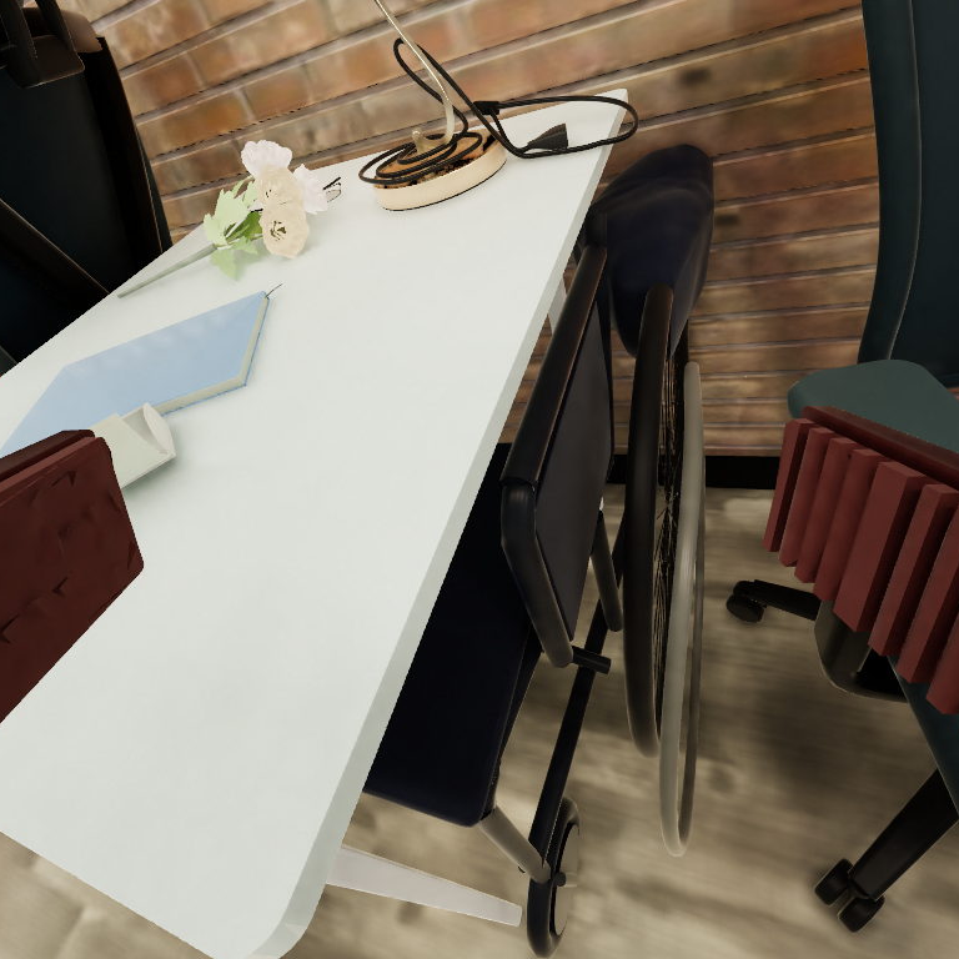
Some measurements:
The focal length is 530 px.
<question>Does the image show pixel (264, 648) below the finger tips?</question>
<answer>Yes.</answer>
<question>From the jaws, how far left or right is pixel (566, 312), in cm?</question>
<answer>Right: 10 cm.</answer>
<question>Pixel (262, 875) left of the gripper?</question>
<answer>Yes.</answer>
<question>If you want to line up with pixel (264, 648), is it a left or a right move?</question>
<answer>Left.</answer>
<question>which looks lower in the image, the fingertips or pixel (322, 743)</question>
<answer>Pixel (322, 743).</answer>
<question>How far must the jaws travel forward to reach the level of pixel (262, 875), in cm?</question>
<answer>Approximately 3 cm.</answer>
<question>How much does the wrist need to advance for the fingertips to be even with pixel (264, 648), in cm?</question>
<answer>Approximately 11 cm.</answer>
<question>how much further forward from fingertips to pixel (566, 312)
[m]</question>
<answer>Approximately 0.40 m.</answer>
